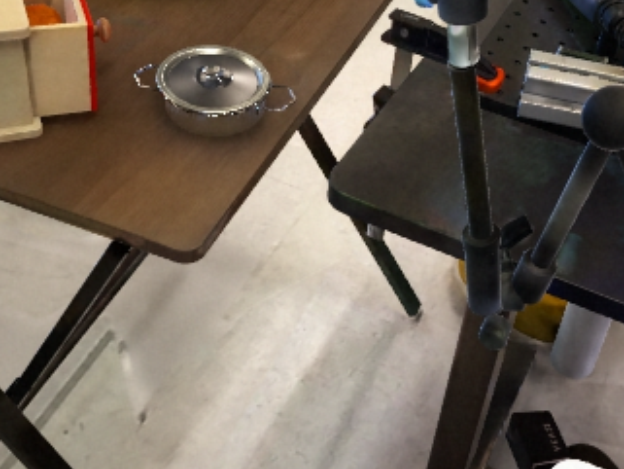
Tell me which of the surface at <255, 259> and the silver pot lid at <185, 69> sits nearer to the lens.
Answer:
The silver pot lid at <185, 69>, I think.
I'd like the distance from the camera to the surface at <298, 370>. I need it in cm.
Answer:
158 cm.
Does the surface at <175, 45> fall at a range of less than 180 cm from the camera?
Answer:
yes
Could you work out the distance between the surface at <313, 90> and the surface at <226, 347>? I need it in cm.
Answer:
Roughly 75 cm.
